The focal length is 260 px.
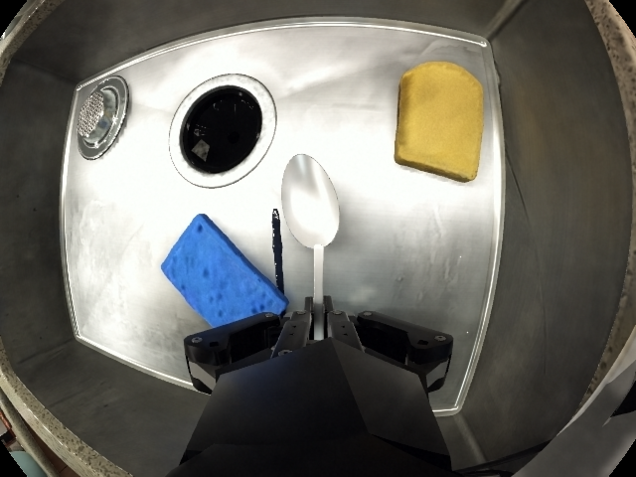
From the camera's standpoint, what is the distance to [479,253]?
0.636 feet

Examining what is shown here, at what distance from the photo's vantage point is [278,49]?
7.71 inches

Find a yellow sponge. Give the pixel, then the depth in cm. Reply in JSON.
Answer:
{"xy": [423, 145], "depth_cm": 17.4}

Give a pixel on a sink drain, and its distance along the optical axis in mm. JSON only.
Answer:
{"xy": [221, 119], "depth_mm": 242}

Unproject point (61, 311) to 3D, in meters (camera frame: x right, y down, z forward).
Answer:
(-0.371, 0.106, 0.231)

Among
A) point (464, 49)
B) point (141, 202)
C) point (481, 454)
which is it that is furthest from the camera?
point (141, 202)

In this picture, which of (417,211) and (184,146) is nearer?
(417,211)

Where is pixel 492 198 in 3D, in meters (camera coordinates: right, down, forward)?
(0.151, -0.035, 0.187)

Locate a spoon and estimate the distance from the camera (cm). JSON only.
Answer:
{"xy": [302, 188], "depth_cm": 18.6}

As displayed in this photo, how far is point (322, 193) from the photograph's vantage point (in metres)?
0.18

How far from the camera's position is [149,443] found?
140mm

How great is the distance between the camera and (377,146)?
0.20 metres

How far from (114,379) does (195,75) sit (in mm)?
354

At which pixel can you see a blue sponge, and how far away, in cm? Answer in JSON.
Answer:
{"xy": [196, 256], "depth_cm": 21.1}

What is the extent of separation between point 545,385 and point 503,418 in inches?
2.20

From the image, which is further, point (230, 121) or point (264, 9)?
point (230, 121)

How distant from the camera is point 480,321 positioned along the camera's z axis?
0.20 metres

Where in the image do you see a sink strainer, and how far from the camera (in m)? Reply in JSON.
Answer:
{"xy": [102, 105], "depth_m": 0.199}

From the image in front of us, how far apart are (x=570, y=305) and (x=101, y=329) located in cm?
47.4

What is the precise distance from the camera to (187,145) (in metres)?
0.23

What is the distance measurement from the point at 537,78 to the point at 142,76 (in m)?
0.38

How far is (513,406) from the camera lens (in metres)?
0.12
